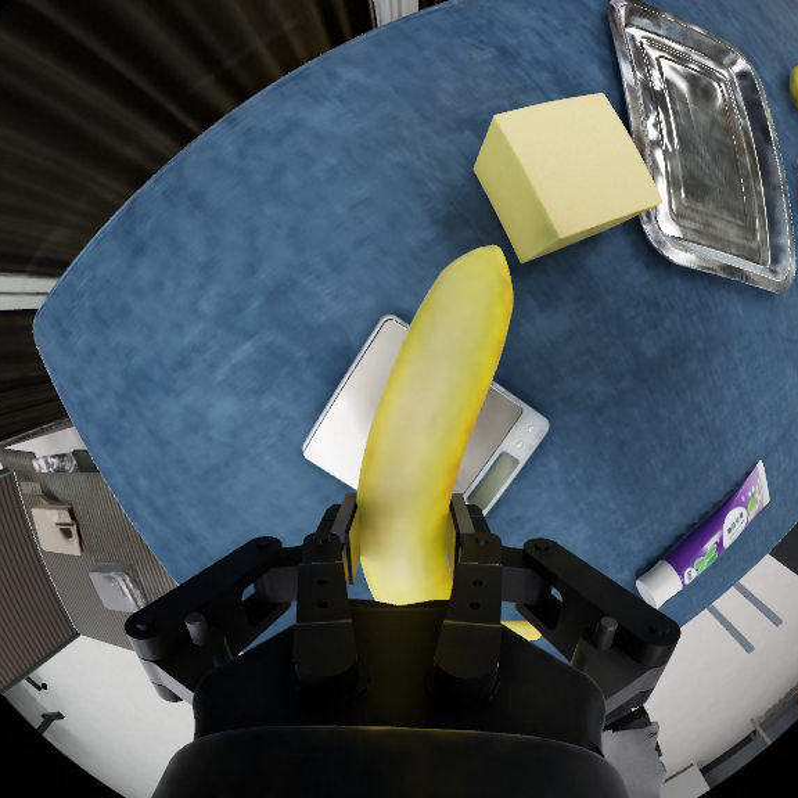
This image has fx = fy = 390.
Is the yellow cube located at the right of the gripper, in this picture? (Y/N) Y
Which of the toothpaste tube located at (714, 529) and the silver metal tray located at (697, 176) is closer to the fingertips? the toothpaste tube
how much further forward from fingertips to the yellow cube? roughly 2.2 cm
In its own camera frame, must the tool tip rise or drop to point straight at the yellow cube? up
